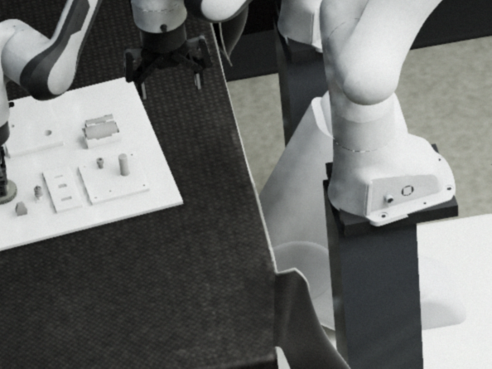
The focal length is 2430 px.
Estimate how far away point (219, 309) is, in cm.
414.7
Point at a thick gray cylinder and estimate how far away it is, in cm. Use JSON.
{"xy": [101, 128], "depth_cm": 448.5}
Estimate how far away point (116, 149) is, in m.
4.48
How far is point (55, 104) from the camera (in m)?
4.60
